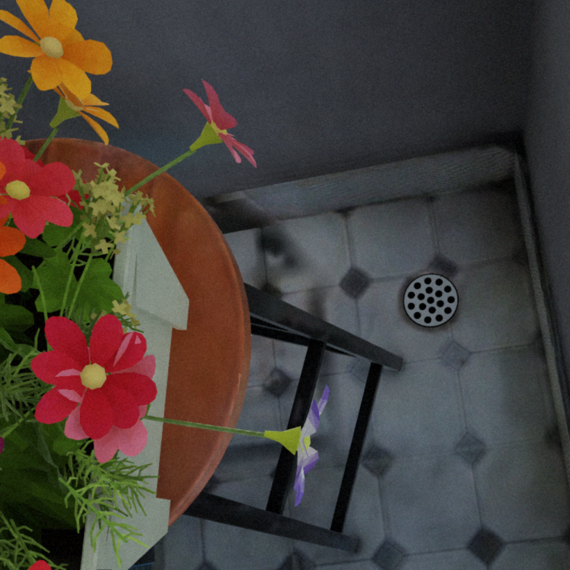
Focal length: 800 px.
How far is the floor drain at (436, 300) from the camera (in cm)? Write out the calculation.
Real size ~ 8.3 cm
Opposite edges: (403, 300), (458, 300)
Apparent size = 458 - 403 = 55 px
Depth = focal length * real size / apparent size = 800 * 8.3 / 55 = 120.7 cm
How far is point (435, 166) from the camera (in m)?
1.14
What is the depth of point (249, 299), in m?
0.66
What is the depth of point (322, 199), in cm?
120.4
